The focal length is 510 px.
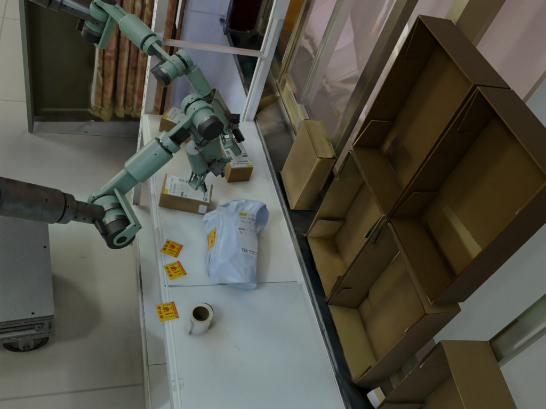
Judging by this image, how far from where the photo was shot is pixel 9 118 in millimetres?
2584

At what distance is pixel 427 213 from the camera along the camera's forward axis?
3.735 ft

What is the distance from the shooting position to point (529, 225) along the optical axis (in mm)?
849

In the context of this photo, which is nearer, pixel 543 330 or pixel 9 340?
pixel 543 330

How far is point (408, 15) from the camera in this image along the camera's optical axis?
128.5 centimetres

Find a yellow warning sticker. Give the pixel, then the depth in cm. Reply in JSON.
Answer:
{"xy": [173, 247], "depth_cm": 141.7}

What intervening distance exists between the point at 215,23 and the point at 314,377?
5.533 feet

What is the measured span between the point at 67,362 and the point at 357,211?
3.969 feet

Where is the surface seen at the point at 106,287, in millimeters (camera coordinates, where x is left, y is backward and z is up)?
(688, -2105, -345)

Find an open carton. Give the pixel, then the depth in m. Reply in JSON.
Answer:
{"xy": [492, 170], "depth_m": 0.962}

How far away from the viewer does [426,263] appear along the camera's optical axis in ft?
3.531

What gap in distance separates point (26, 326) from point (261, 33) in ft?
4.948

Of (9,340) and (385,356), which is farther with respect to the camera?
(9,340)

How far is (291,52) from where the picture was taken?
1948mm

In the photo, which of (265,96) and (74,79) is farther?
(74,79)

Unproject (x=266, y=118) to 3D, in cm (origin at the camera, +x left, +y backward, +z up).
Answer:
(2.3, -188.5, 31.9)

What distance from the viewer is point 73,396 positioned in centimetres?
178.8

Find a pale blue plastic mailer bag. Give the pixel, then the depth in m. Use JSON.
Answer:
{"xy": [238, 218], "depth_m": 1.384}

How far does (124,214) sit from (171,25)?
1247 mm

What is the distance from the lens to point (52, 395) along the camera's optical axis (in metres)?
1.771

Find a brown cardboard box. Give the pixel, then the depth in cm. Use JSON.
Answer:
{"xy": [310, 157], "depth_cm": 149.3}
